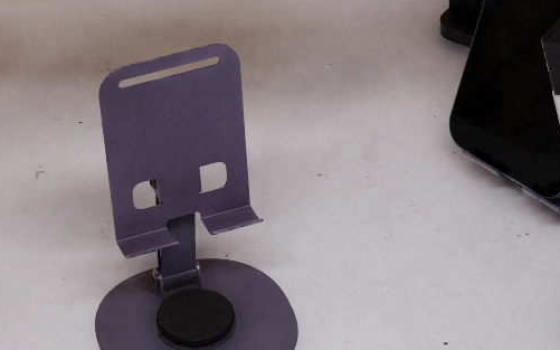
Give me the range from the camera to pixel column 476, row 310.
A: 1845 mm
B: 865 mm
B
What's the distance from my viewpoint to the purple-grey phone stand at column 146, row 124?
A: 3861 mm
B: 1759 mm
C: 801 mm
C
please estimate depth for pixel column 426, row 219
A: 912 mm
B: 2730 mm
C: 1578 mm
A
